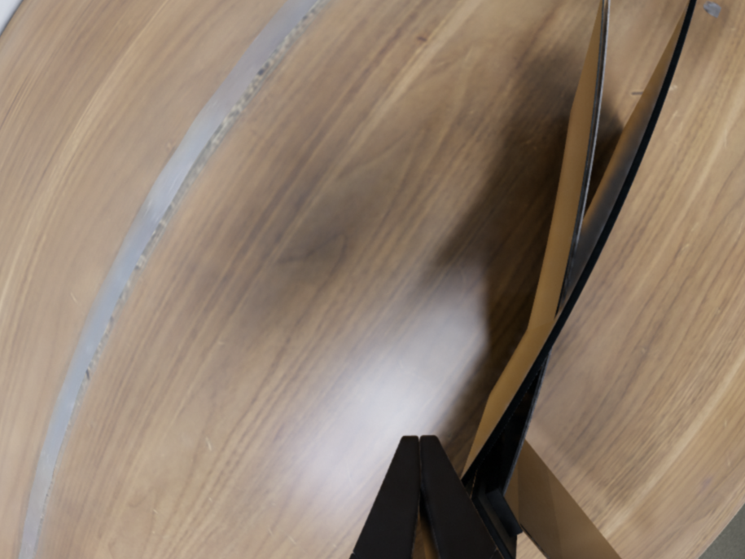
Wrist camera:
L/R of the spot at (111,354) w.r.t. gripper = left
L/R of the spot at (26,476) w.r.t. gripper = left
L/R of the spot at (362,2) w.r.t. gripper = left
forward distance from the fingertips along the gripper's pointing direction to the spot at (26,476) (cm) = 4.8
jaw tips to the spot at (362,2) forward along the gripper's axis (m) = 0.210
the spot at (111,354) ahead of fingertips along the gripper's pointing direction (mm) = 106
